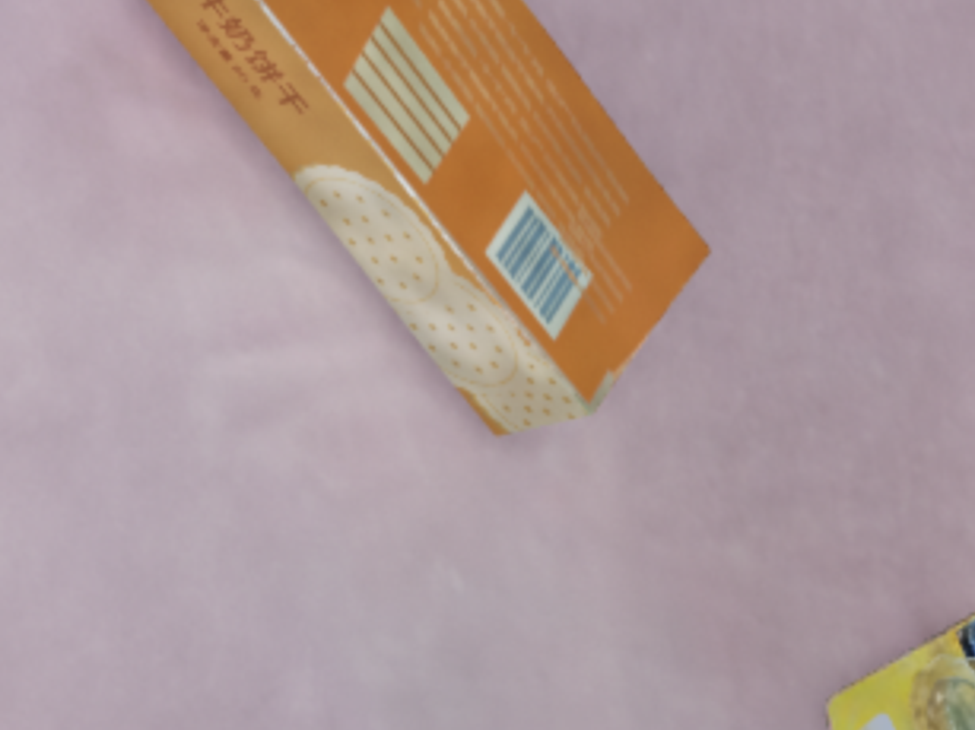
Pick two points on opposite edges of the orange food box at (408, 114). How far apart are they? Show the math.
Actual size ≈ 9.8 cm
Edges: (305, 196), (534, 16)
Size in the image = √((534 − 305)² + (196 − 16)²) = 291 px
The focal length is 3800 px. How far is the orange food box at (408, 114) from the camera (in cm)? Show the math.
Distance = focal length × actual size ÷ size in the image = 3800 × 9.8 ÷ 291 = 128.0 cm
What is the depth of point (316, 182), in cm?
126.3
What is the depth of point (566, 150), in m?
1.268
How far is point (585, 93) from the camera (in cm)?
127.8
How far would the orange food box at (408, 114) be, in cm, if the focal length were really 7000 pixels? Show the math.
Distance = focal length × actual size ÷ size in the image = 7000 × 9.8 ÷ 291 = 235.7 cm
